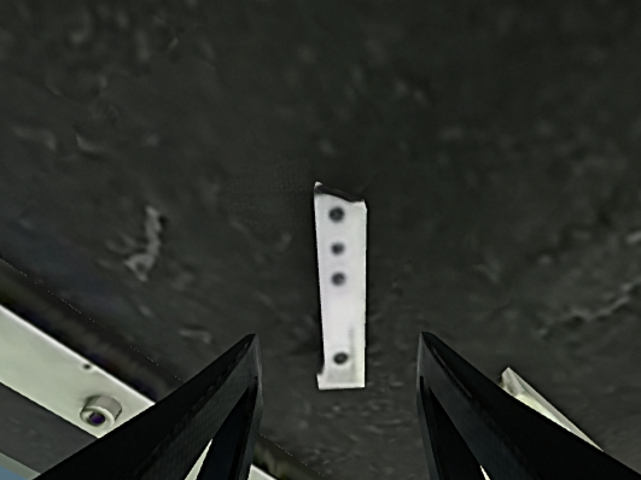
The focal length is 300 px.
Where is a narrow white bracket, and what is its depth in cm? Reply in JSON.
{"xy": [342, 261], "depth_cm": 10.7}
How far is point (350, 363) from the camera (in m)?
0.124
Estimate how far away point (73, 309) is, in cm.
12.9
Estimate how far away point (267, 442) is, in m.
0.158
